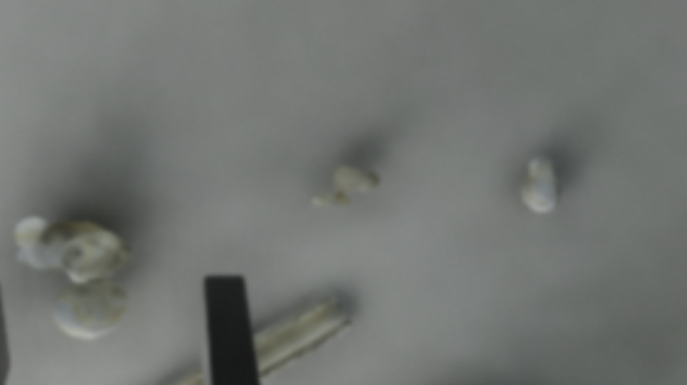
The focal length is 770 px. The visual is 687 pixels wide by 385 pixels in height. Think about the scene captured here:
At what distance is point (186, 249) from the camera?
0.482 ft

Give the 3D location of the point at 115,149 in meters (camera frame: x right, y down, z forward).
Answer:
(-0.041, -0.008, 0.133)

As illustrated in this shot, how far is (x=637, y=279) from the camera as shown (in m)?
0.173

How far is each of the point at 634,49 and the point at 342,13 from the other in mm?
51

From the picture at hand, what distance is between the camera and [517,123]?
14.8 cm

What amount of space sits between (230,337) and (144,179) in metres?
0.037

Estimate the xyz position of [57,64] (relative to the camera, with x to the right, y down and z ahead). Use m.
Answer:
(-0.048, -0.022, 0.123)

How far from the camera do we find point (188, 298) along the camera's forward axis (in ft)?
0.502

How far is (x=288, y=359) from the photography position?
0.533 feet

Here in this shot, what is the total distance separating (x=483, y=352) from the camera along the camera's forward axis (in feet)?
0.576

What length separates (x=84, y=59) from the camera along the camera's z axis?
0.406 feet

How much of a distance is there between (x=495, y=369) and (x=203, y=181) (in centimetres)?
8.1

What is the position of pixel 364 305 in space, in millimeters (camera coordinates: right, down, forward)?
(4, 24, 163)

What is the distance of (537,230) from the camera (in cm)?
16.1

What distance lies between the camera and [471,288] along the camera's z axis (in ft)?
0.544
